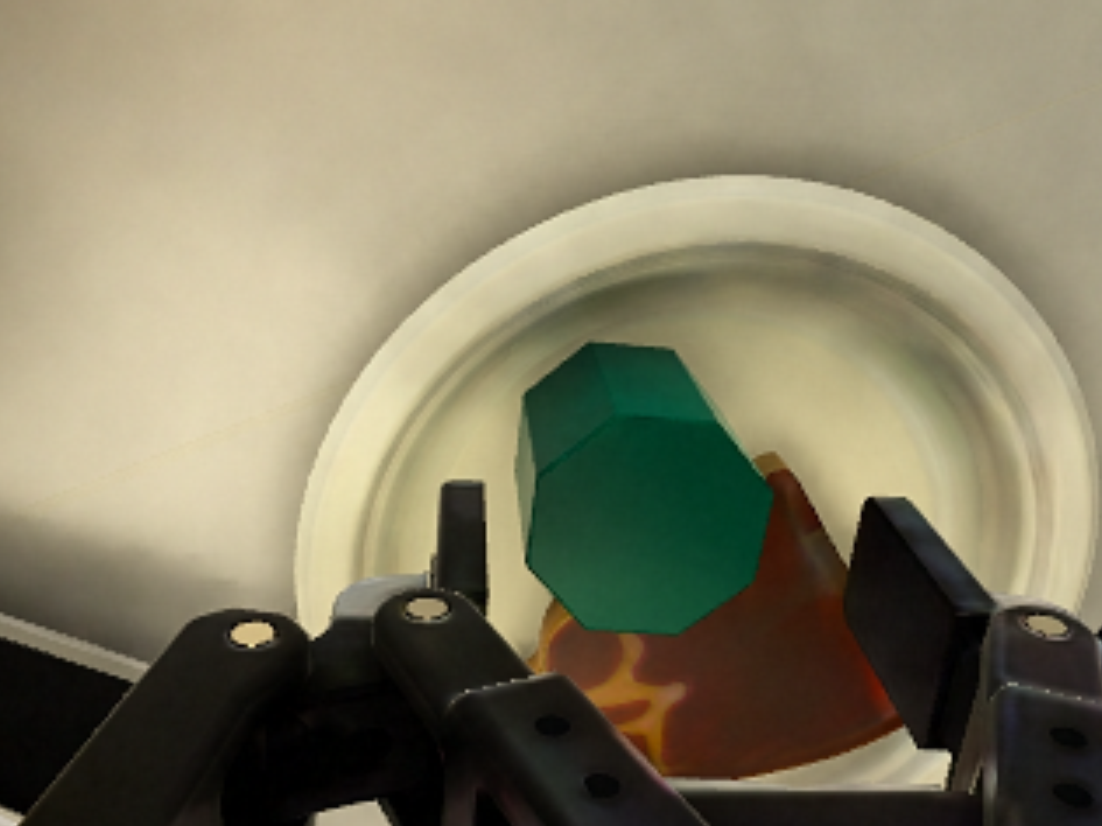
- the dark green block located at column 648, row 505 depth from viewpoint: 7 inches
